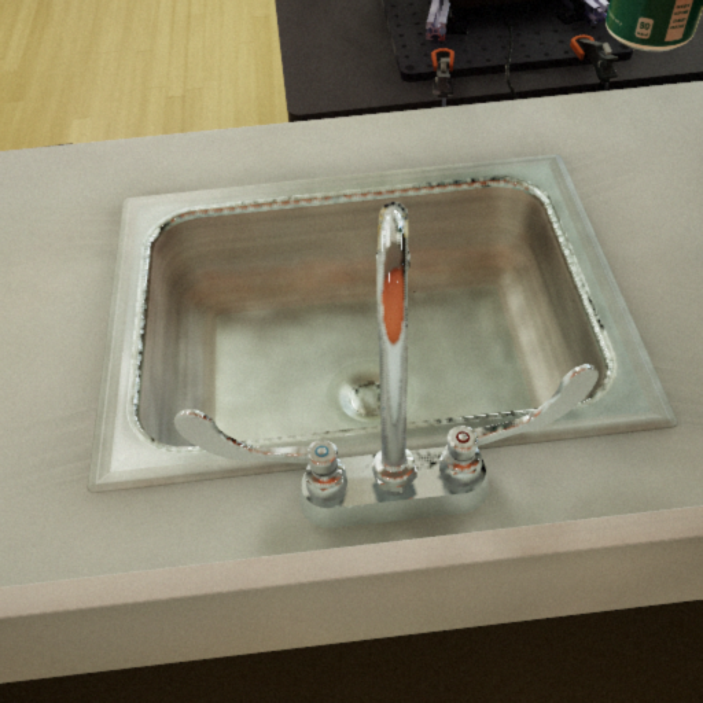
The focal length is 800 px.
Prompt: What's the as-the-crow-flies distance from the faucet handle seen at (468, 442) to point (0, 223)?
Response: 0.580 m

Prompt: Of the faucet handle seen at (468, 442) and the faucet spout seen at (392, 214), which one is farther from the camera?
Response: the faucet handle

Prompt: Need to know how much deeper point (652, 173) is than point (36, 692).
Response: 0.287 m

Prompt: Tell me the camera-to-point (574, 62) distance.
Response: 1.027 m

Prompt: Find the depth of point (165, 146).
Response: 0.936 m

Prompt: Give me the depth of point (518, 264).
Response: 0.919 m

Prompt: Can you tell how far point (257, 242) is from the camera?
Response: 0.896 m

